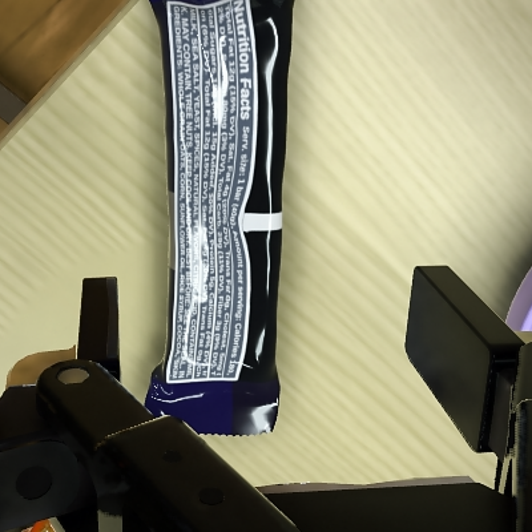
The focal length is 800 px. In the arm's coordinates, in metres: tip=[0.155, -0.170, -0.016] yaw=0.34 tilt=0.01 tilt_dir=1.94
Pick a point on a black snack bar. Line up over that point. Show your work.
Black snack bar: at (210, 85)
Where the gripper would land: (215, 199)
Gap right in the image ≈ -0.002 m
Gap up in the image ≈ 0.035 m
Image right, in the arm's axes = (cos(yaw), sin(yaw)) = (cos(0.34), sin(0.34)) = (0.943, 0.333)
Image up, in the arm's axes = (-sin(yaw), cos(yaw)) = (-0.333, 0.943)
Move = gap right × image right + gap up × image up = -0.002 × (0.943, 0.333) + 0.035 × (-0.333, 0.943) = (-0.014, 0.032) m
New position = tip + move = (0.155, -0.170) + (-0.014, 0.032) = (0.141, -0.138) m
Distance to move = √((-0.014)² + 0.032²) = 0.035 m
Lined up before the move (within 0.02 m)? 0.035 ≥ 0.02, so no
